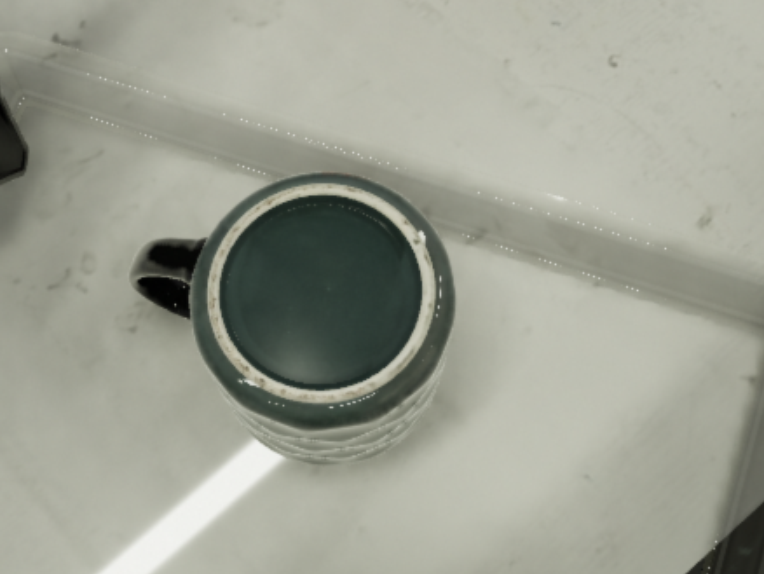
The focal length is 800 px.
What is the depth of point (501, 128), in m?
0.354
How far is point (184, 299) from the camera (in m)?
0.329
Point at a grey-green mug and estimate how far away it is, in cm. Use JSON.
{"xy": [313, 381], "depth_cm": 24.5}
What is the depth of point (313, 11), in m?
0.369
